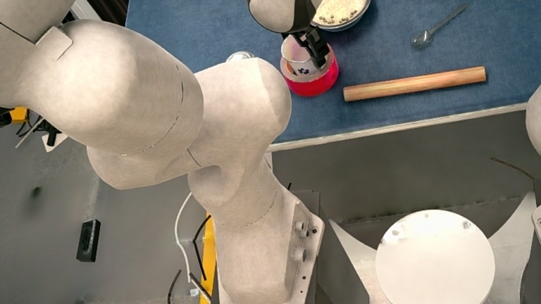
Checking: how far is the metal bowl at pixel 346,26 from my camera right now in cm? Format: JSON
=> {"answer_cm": 116.6}
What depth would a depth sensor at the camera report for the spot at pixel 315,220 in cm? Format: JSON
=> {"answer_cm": 100.7}
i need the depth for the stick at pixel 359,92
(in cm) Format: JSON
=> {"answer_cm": 109.0}
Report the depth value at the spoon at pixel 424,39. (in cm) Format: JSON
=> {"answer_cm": 113.0}
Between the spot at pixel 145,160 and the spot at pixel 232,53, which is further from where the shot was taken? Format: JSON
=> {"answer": "spot at pixel 232,53"}
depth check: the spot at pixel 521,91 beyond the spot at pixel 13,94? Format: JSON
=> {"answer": true}
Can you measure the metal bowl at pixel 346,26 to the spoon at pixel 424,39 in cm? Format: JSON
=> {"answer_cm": 14.5}
